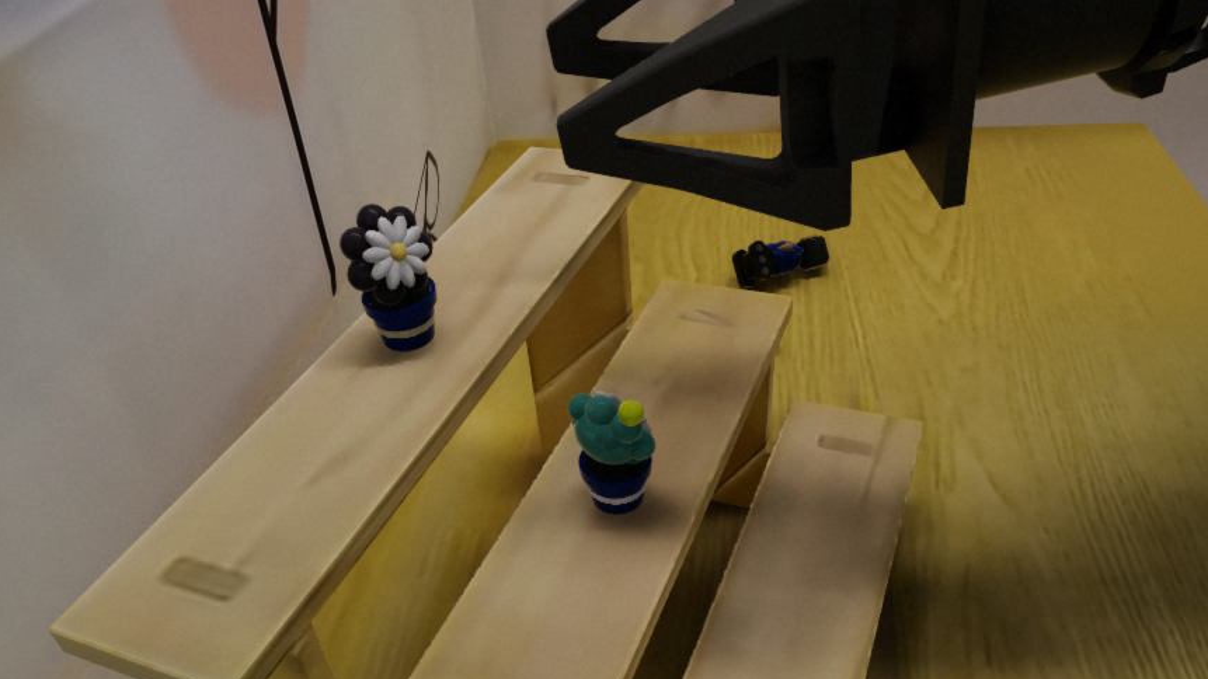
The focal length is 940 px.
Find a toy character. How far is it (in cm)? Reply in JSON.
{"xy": [800, 256], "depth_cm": 61.5}
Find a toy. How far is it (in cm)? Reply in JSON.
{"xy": [623, 437], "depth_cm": 29.8}
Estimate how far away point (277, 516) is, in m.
0.259
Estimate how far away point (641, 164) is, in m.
0.257
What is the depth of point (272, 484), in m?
0.269
